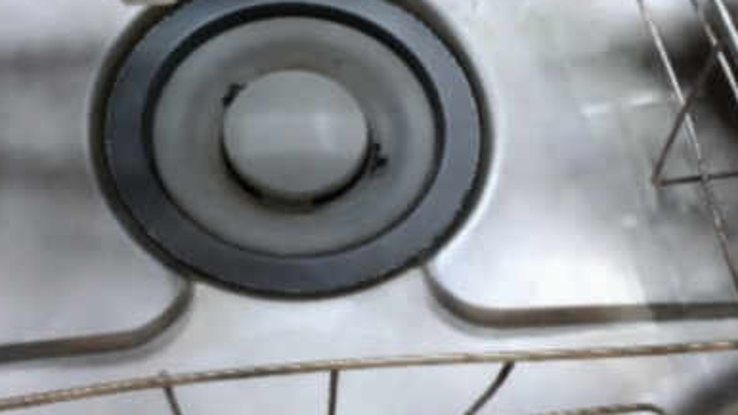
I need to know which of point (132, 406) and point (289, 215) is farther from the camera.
point (289, 215)
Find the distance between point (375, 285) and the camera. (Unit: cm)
43.2 centimetres
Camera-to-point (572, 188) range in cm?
45.6 centimetres
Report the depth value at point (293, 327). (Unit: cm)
41.8 centimetres
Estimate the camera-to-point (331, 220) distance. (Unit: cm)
47.1 centimetres
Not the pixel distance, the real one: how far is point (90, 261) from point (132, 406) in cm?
6.9 centimetres
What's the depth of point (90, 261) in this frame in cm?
42.0 centimetres
